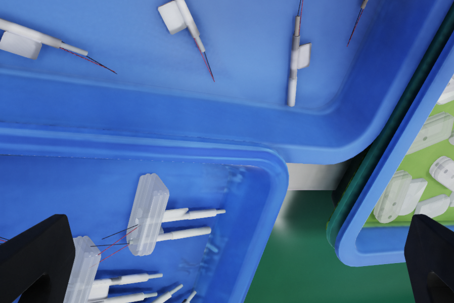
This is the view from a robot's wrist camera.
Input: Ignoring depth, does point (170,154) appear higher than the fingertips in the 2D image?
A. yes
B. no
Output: A. yes
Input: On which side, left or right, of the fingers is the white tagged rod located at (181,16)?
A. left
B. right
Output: A. left
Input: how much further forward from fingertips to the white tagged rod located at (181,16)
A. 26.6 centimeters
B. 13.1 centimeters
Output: B. 13.1 centimeters
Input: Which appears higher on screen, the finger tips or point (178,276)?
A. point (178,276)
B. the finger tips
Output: B. the finger tips
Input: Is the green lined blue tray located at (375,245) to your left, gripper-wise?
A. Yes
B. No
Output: B. No
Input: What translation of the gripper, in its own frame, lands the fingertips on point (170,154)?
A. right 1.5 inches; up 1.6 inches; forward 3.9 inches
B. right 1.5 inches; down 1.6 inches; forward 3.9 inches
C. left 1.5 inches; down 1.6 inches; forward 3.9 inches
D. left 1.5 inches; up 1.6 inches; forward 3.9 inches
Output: C. left 1.5 inches; down 1.6 inches; forward 3.9 inches
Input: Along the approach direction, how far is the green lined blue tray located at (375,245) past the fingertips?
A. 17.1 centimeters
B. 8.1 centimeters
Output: A. 17.1 centimeters
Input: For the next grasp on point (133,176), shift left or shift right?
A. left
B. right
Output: A. left
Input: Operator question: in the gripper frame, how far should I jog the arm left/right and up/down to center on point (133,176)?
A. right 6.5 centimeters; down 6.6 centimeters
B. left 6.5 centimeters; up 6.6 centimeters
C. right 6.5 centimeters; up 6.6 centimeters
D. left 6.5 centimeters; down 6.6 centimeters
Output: D. left 6.5 centimeters; down 6.6 centimeters
